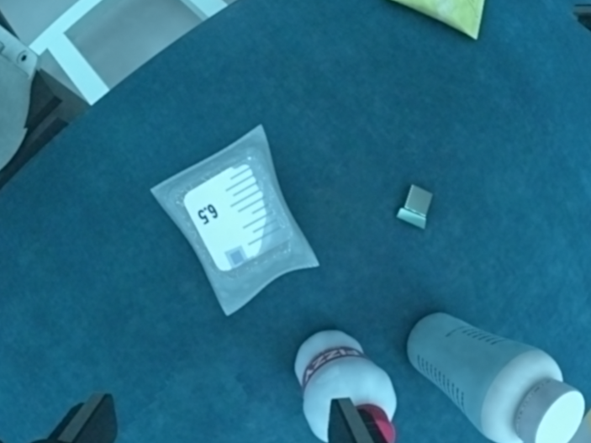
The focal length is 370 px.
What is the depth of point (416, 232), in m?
0.321
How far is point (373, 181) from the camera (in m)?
0.324
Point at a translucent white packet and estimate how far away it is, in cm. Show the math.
Pixel: (254, 248)
Endpoints: (206, 158), (276, 277)
Apparent span = sqrt((276 - 206)**2 + (277 - 158)**2) = 138 px
Actual span ~ 11.6 cm
Distance = focal length * actual span / apparent span = 370 * 11.6 / 138 = 31.1 cm
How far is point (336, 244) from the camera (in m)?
0.324
